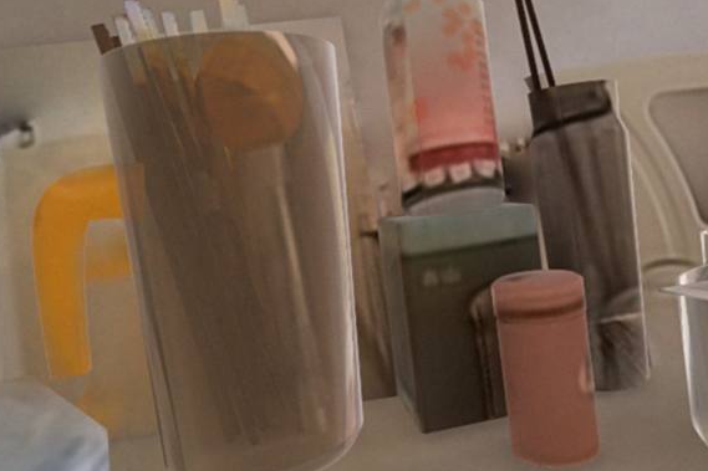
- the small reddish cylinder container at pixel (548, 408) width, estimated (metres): 0.041
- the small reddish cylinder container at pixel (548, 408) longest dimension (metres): 0.066
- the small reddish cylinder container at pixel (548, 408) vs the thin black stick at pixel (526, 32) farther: thin black stick
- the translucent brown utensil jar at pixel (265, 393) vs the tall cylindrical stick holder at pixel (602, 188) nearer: translucent brown utensil jar
